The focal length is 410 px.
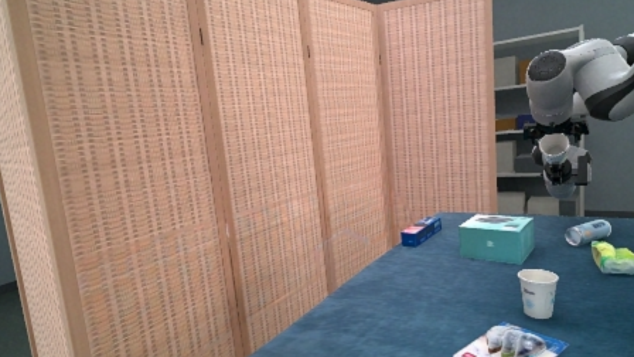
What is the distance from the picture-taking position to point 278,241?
1415 mm

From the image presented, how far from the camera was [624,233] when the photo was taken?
4.141 ft

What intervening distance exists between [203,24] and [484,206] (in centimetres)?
141.4

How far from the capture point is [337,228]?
170.6 cm

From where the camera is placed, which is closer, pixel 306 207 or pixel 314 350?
pixel 314 350

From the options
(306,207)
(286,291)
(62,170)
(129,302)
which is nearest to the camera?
(62,170)

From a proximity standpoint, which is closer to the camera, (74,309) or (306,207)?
(74,309)

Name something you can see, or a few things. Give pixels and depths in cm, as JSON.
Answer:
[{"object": "light blue drink can", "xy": [588, 233], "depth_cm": 117.7}, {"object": "paper cup", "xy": [534, 299], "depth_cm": 79.7}, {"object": "teal green product box", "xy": [503, 233], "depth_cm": 111.0}]

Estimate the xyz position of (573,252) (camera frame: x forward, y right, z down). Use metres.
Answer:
(1.139, 0.728, 0.211)

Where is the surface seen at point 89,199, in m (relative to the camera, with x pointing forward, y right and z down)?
(0.895, -0.497, 0.045)

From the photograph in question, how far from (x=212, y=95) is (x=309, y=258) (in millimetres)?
714

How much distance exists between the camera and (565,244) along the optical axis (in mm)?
1215

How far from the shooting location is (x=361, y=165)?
6.026 feet

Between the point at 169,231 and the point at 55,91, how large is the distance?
0.412 metres

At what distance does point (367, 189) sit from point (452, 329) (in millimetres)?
1104

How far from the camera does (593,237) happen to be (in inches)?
46.75

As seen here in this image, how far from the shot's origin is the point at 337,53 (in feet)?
5.559

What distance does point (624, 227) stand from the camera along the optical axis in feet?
4.320
